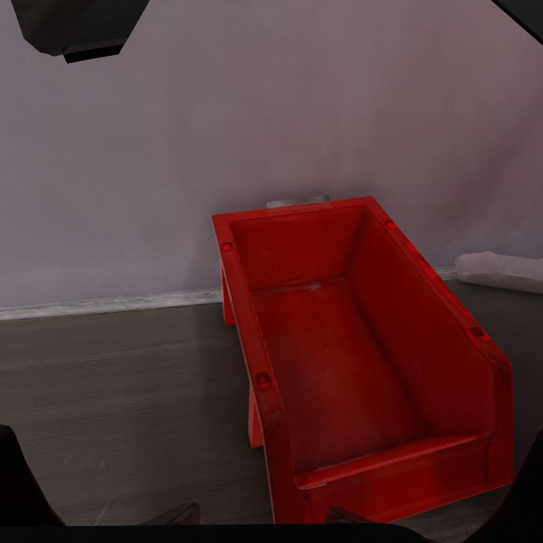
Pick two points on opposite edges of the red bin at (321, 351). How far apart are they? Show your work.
True span ≈ 18.4 cm
Edges: (337, 200), (405, 518)
Span in the image = sqrt((405 - 337)^2 + (518 - 200)^2) = 325 px
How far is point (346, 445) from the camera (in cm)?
20.0
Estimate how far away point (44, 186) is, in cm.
22.2
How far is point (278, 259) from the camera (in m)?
0.26
